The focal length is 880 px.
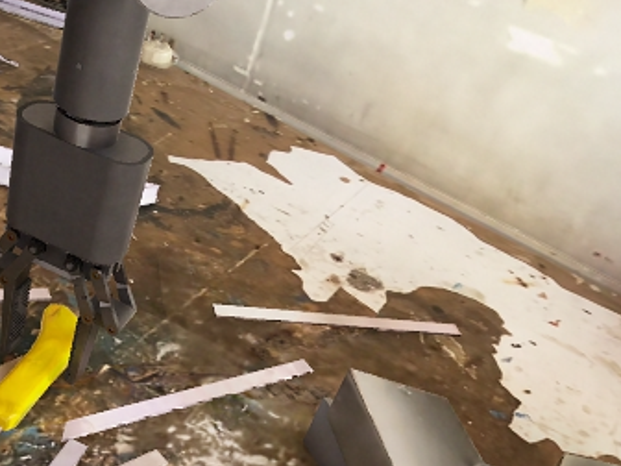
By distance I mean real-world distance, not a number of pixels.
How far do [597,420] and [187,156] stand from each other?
1.771ft

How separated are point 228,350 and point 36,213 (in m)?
0.26

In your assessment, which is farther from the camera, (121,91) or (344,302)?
(344,302)

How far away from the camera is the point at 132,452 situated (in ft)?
2.10

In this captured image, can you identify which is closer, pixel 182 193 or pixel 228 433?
pixel 228 433

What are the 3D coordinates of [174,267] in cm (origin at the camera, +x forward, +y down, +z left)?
(85.8, 3.4, 13.4)

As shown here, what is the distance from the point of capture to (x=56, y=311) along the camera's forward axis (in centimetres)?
71.1

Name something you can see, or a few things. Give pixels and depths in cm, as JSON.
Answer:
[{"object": "white strip", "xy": [85, 428], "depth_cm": 64.0}, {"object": "yellow utility knife", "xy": [61, 322], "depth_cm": 70.1}]

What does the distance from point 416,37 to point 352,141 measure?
16.4 cm

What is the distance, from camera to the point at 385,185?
3.815ft

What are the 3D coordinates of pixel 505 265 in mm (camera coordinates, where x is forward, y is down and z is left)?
(1087, 41, -232)

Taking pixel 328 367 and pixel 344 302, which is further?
pixel 344 302

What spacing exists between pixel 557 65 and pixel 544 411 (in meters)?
0.43

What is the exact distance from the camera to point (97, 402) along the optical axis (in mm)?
671

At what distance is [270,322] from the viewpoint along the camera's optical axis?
0.83m

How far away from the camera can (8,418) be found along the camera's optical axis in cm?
60.5

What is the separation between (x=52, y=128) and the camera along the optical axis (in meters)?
0.55

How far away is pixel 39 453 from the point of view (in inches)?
23.97
